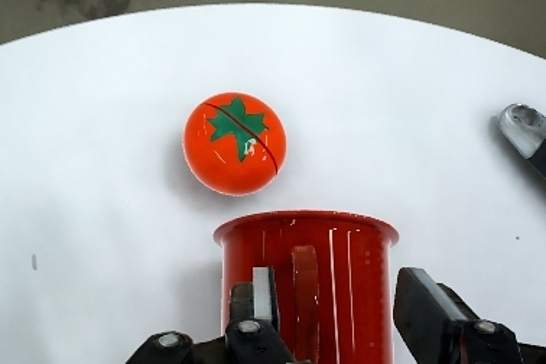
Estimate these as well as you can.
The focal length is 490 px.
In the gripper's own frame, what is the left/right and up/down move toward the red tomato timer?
left by 3.7 cm, then up by 3.5 cm
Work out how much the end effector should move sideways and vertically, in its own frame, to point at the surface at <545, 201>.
right by 16.6 cm, then down by 1.4 cm
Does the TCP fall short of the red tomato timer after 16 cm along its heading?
no
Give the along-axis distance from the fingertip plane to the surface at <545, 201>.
16.2 cm
